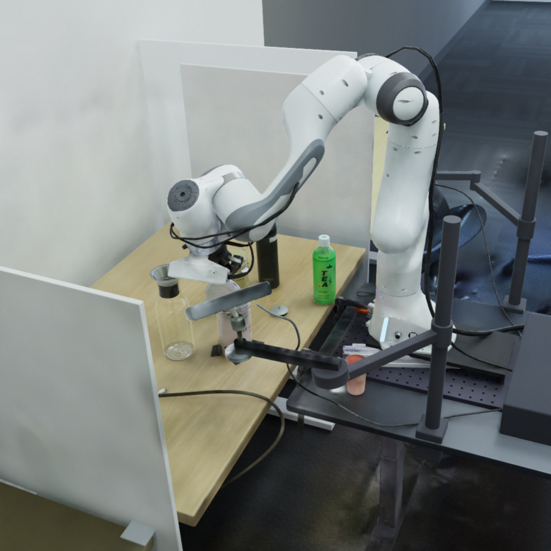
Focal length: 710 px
Find the true width of the green tea bottle seen at (323, 284). In cm, please. Answer: 6 cm
Estimate the camera's range to the dark cable seen at (162, 395). In cm, please. Answer: 172 cm
